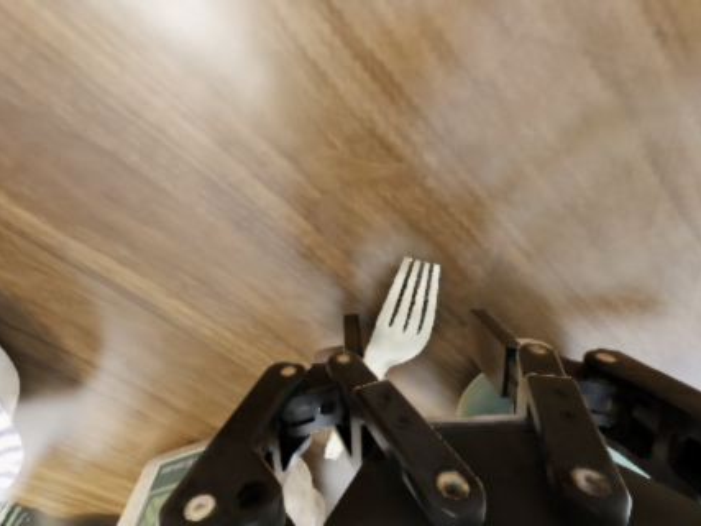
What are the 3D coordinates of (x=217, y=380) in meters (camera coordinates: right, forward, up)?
(-0.075, 0.192, -0.065)

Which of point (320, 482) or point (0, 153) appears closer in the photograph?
point (0, 153)

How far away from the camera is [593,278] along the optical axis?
170 millimetres

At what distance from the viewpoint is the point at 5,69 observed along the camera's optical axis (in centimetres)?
11.5

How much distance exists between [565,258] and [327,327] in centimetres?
11.6

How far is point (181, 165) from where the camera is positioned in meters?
0.134

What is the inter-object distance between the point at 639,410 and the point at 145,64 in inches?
7.62

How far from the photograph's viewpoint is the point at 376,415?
0.085 meters

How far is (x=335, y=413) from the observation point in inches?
4.59

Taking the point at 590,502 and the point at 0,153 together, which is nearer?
the point at 590,502

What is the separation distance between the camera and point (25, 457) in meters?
0.218

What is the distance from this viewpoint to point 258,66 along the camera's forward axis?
4.70 inches

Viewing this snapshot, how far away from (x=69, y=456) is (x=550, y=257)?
30.7 cm

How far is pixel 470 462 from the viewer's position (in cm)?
7.9

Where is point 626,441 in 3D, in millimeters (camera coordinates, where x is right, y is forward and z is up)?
(84, 110, -54)

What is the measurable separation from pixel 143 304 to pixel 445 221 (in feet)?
0.481

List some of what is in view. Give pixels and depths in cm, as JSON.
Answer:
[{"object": "cream utensil", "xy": [403, 347], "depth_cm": 16.6}]

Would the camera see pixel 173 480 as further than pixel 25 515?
No
